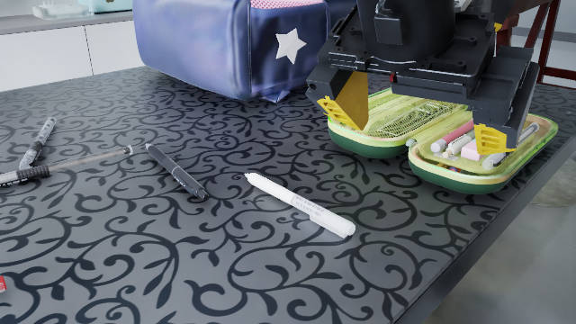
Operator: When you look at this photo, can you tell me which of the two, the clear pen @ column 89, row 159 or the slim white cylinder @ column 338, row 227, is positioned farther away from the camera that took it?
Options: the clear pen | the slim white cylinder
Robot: the clear pen
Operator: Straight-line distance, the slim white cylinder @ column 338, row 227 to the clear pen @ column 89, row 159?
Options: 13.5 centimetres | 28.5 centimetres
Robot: 28.5 centimetres
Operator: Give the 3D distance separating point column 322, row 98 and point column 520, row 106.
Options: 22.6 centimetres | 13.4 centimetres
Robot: 13.4 centimetres
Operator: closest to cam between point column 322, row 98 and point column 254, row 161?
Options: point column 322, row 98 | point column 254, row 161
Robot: point column 322, row 98
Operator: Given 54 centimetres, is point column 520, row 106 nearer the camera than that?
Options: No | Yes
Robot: Yes
